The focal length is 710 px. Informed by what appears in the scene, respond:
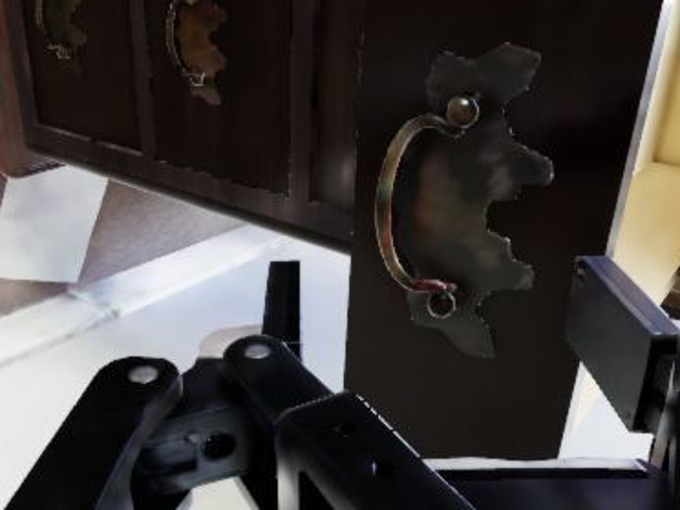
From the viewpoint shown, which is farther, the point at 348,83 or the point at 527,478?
the point at 348,83

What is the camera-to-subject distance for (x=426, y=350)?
252 millimetres

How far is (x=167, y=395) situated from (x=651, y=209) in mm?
450

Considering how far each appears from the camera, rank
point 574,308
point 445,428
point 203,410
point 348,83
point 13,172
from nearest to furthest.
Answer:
1. point 203,410
2. point 574,308
3. point 445,428
4. point 348,83
5. point 13,172

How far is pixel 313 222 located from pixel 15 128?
37.9cm

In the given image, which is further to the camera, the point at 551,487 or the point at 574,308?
the point at 574,308

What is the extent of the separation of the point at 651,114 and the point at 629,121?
1.325 ft

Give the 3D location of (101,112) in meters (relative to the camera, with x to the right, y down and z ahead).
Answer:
(-0.218, -0.130, 0.643)

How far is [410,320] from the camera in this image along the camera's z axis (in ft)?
0.82

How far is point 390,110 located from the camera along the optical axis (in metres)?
0.23

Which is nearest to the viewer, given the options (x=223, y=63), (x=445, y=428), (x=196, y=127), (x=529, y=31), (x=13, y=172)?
(x=529, y=31)

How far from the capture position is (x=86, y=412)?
103 millimetres

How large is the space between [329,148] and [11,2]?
372 millimetres

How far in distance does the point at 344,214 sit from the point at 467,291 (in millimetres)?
285

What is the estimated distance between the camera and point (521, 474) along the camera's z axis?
0.310 ft

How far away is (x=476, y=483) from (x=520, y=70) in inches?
5.41

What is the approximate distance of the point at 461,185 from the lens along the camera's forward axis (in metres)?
0.22

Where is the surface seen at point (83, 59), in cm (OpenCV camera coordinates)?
(-23.1, -17.6, 63.4)

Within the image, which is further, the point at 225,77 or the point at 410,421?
the point at 225,77

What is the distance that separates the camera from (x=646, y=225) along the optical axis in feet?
1.52

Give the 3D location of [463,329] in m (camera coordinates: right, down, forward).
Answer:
(0.041, 0.025, 0.239)

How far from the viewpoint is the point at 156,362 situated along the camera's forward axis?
0.12 meters

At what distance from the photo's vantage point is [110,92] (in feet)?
2.06
